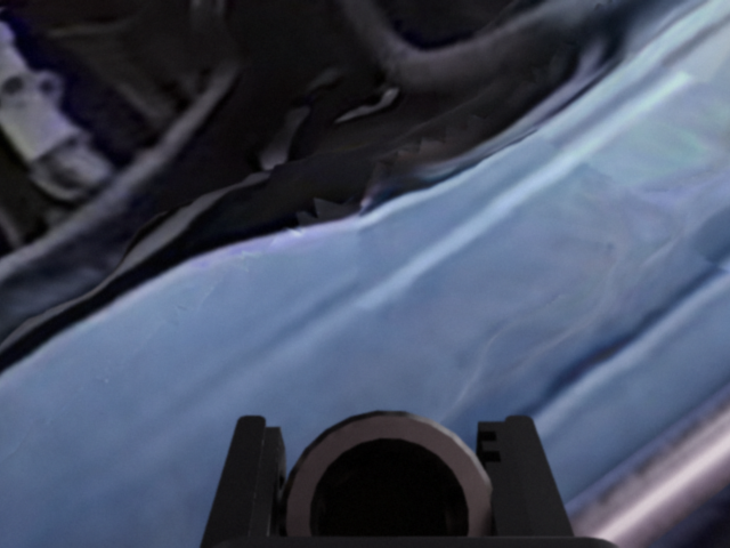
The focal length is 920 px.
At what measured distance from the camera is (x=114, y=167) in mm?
348

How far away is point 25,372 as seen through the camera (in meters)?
0.232

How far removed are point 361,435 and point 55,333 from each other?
0.485 feet

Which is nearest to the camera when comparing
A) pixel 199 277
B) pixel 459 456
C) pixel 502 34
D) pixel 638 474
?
pixel 459 456

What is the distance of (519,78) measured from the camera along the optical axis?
0.297m

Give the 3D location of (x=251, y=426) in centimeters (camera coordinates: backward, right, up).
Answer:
(-12.1, -1.5, -2.0)

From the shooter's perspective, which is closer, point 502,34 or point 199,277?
point 199,277

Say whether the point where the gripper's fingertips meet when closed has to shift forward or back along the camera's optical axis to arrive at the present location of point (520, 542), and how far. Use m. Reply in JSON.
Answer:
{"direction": "back", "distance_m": 0.078}

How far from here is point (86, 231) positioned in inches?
13.65

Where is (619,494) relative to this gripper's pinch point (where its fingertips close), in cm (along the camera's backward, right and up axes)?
(-5.7, 4.8, -1.8)

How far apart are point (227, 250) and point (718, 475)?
132mm

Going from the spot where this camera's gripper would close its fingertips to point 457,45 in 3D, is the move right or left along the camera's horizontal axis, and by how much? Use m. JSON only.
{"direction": "right", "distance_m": 0.030}

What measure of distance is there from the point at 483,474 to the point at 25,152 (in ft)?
0.904

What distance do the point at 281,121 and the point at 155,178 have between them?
5.3 cm

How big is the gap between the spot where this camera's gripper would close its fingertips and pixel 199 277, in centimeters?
12.8

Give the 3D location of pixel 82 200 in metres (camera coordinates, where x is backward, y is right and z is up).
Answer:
(-0.345, -0.106, 0.028)

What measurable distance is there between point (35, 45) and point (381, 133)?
14.3 centimetres

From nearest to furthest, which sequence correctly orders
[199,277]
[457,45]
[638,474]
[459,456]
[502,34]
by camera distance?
[459,456], [638,474], [199,277], [502,34], [457,45]

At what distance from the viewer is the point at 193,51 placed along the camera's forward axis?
0.369 meters

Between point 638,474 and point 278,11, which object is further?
point 278,11

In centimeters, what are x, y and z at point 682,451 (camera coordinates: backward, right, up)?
(-18.6, 6.4, -3.6)

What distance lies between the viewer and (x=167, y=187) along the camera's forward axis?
35.6 cm

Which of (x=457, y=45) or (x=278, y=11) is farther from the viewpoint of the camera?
(x=278, y=11)

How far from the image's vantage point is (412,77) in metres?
0.338

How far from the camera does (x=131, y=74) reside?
1.178 ft

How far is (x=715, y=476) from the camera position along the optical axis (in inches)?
7.28

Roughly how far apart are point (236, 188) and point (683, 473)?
0.136m
